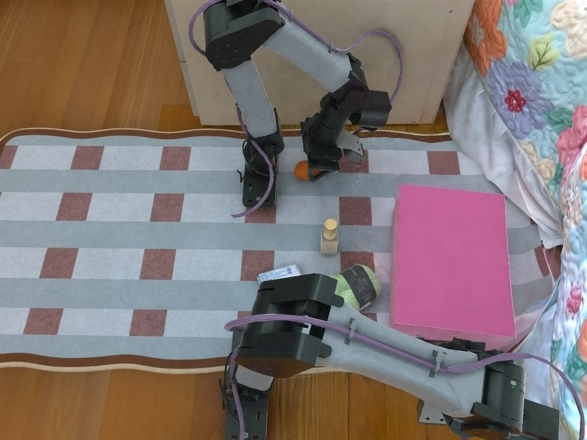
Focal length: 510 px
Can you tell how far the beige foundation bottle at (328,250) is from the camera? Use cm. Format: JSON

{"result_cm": 104.1}

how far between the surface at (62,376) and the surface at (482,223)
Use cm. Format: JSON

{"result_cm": 83.9}

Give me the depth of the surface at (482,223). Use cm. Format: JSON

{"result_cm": 96.9}

